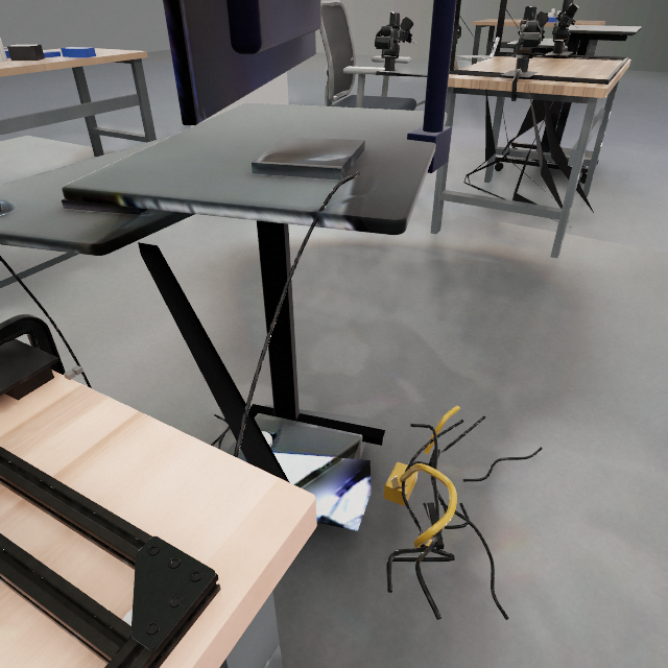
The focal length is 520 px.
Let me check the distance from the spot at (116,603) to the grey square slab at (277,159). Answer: 56cm
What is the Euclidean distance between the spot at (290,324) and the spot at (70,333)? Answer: 123cm
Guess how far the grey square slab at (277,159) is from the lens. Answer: 71cm
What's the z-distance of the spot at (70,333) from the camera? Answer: 213cm
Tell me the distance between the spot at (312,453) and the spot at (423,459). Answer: 35cm
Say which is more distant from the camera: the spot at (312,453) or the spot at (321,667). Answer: The spot at (312,453)
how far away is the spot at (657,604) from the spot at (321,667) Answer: 78cm
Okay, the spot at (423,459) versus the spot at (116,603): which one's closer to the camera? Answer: The spot at (116,603)
